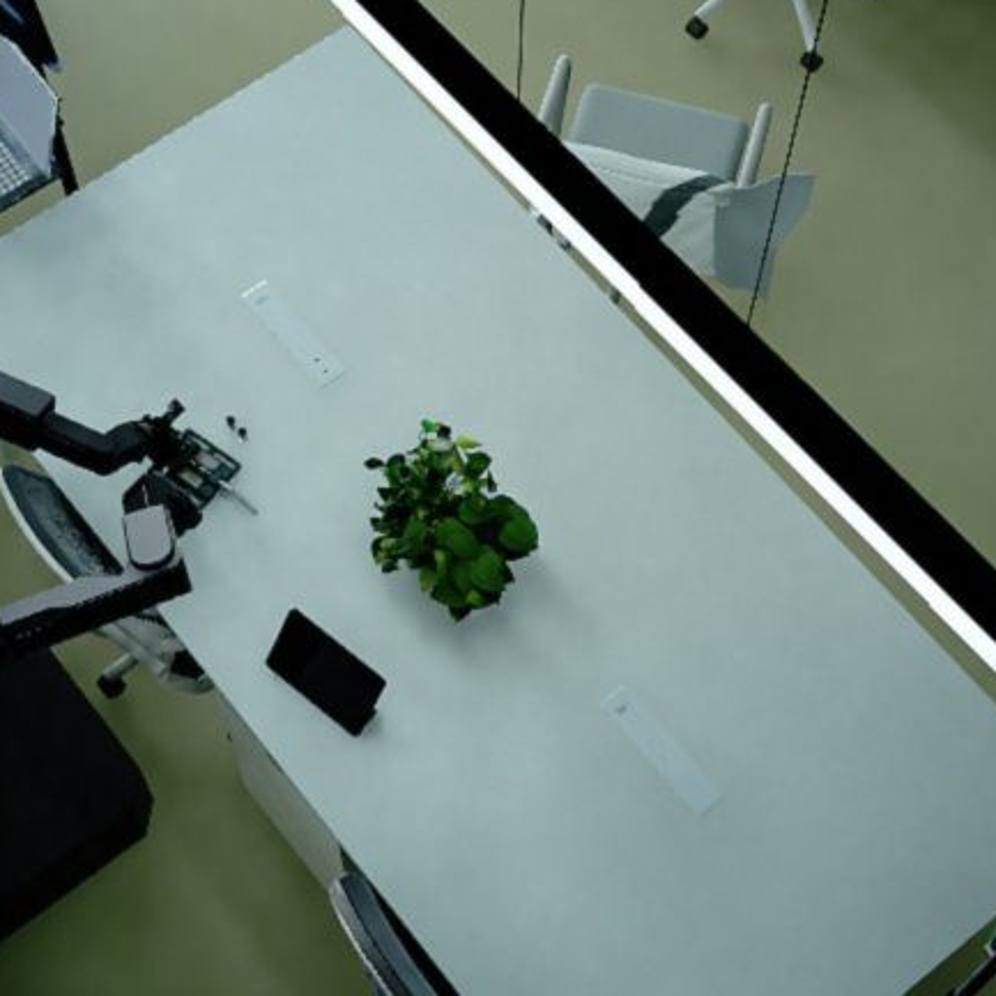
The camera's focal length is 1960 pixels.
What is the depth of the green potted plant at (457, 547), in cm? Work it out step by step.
Physical size ≈ 36.3 cm
Endpoints: (395, 455), (495, 602)
Apparent size = √((495 − 395)² + (602 − 455)²) = 178 px
Depth = focal length × physical size ÷ apparent size = 1960 × 36.3 ÷ 178 = 399.7 cm
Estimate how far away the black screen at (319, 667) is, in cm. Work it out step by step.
Physical size ≈ 25.1 cm
Endpoints: (278, 635), (375, 712)
Apparent size = √((375 − 278)² + (712 − 635)²) = 124 px
Depth = focal length × physical size ÷ apparent size = 1960 × 25.1 ÷ 124 = 396.7 cm
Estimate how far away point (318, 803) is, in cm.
377.4
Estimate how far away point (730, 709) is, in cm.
388.9
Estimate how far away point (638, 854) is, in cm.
374.4
